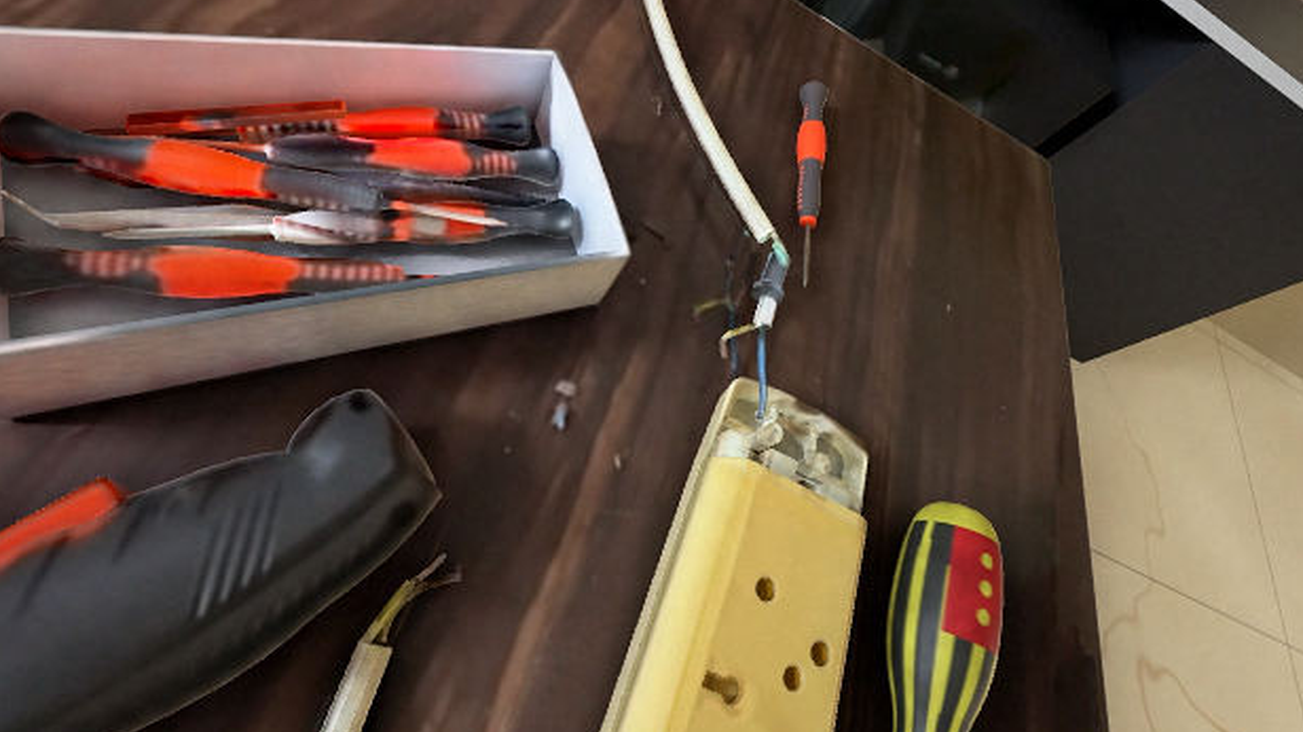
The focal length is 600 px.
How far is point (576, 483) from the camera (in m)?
0.19
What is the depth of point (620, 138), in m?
0.26
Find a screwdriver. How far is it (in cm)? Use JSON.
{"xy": [333, 225], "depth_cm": 18.2}
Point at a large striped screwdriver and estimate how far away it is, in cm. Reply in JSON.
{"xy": [923, 671], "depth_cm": 18.8}
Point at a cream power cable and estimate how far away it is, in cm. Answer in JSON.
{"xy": [756, 221], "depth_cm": 24.3}
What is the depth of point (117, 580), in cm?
11.5
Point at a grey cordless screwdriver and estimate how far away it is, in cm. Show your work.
Pixel: (147, 578)
Endpoints: (34, 512), (177, 710)
Size in pixels = sqrt((177 - 34)^2 + (710 - 512)^2) = 244 px
Physical size ≈ 4.8 cm
Depth = focal length * physical size / size in pixels = 600 * 4.8 / 244 = 11.8 cm
